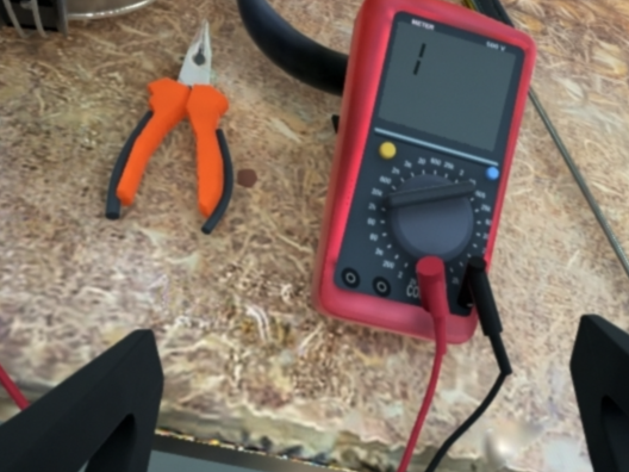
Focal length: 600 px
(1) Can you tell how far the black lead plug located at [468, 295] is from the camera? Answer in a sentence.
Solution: The depth of the black lead plug located at [468, 295] is 27.3 cm.
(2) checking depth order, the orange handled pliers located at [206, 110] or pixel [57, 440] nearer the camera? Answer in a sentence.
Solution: Depth-wise, of the orange handled pliers located at [206, 110] and pixel [57, 440], the nearer is pixel [57, 440].
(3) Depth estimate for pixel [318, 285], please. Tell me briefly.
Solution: The range from the camera to pixel [318, 285] is 27.4 cm.
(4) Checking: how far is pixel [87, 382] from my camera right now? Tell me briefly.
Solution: Looking through the camera, pixel [87, 382] is about 9.4 cm away.
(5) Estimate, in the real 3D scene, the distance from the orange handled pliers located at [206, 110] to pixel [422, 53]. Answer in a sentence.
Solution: The actual distance between the orange handled pliers located at [206, 110] and pixel [422, 53] is close to 12.9 cm.
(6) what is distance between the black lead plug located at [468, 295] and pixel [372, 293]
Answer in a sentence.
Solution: The real-world distance between the black lead plug located at [468, 295] and pixel [372, 293] is approximately 4.5 cm.
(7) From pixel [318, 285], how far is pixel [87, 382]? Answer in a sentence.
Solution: Measured point to point, pixel [318, 285] and pixel [87, 382] are 18.3 cm apart.
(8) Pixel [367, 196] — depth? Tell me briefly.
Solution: Pixel [367, 196] has a depth from the camera of 28.0 cm.
